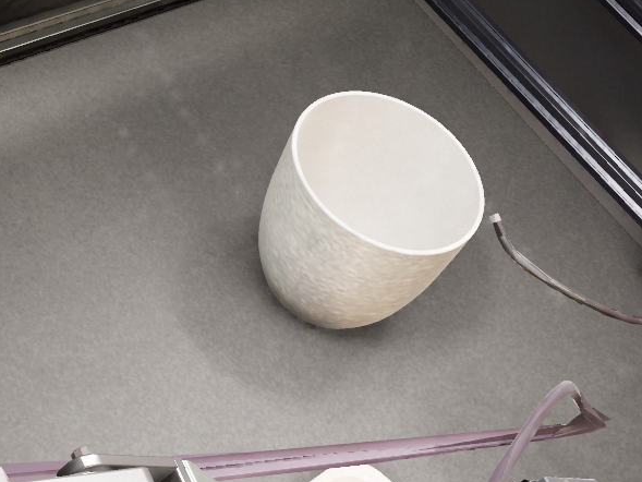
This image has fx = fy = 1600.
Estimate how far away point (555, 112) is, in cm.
118.7
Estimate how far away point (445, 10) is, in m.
1.232
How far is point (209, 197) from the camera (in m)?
1.023
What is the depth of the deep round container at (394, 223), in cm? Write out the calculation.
Physical size ≈ 14.7 cm
Edge pixels: (318, 325), (417, 108)
Size in pixels = √((417 − 318)² + (325 − 108)²) = 239 px
Distance = focal length × physical size / size in pixels = 1600 × 14.7 / 239 = 98.4 cm
